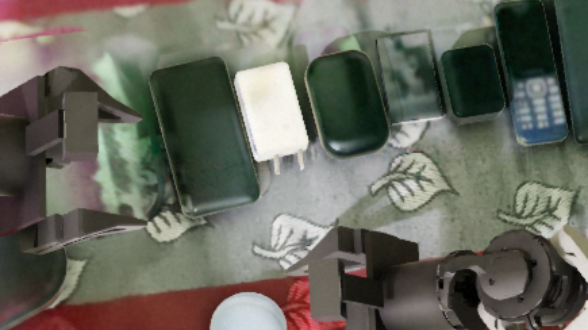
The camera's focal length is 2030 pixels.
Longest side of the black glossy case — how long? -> 9 cm.
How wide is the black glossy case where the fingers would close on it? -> 6 cm.
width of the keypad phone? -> 4 cm.
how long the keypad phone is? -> 13 cm.
